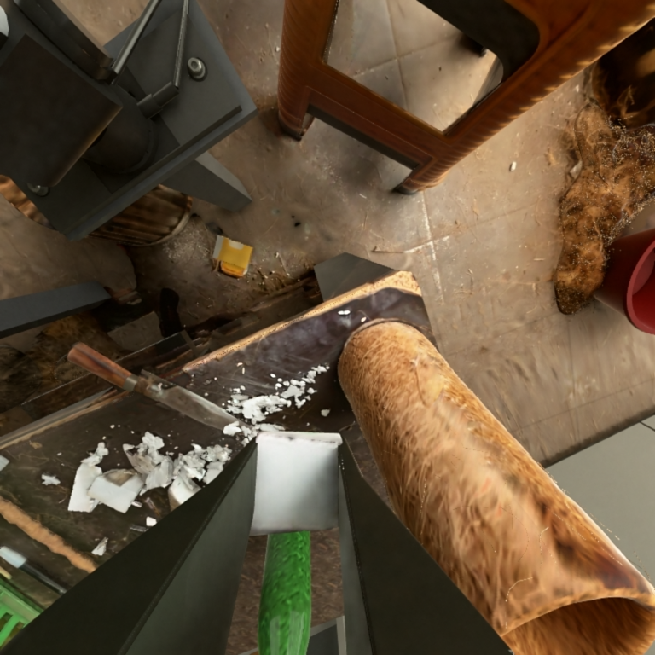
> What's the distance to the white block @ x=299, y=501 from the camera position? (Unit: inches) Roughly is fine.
4 in
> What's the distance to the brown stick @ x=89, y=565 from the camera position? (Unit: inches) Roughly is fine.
15 in
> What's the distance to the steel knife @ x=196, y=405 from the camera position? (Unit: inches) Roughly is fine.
13 in
